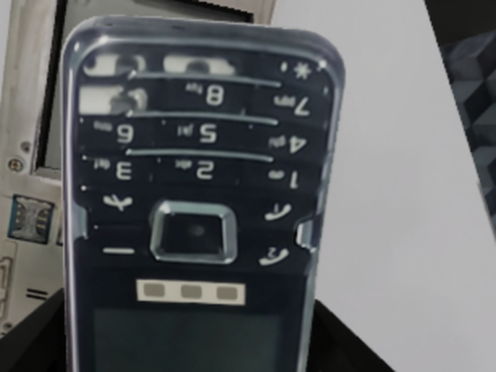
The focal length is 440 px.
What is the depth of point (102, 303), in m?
0.09
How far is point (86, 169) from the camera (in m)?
0.08
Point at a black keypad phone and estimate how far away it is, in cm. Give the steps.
Position in the image: (167, 283)
Edges: (63, 260), (317, 272)
Apparent size = √((317 - 63)² + (272 - 260)²) = 254 px
True size ≈ 5.1 cm
Depth = focal length · true size / apparent size = 440 · 5.1 / 254 = 8.8 cm
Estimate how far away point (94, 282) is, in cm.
8.9
